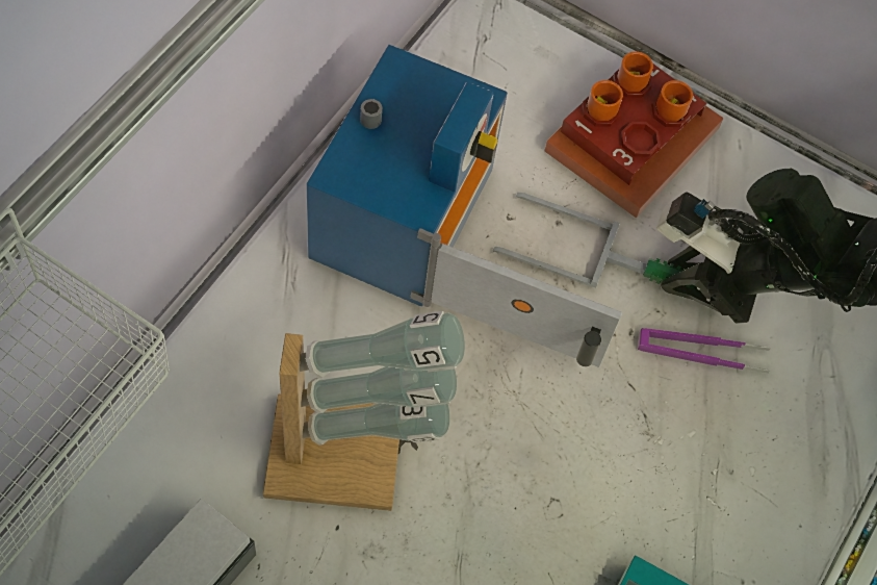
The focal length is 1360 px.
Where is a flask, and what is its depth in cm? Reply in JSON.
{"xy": [441, 348], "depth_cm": 112.1}
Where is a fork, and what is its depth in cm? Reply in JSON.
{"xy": [661, 271], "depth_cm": 149.8}
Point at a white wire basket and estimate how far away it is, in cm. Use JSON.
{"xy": [3, 253], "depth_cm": 104.0}
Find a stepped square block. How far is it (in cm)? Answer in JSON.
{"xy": [659, 162], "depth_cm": 157.2}
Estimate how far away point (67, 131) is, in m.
1.10
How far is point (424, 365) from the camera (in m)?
1.13
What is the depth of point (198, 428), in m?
1.40
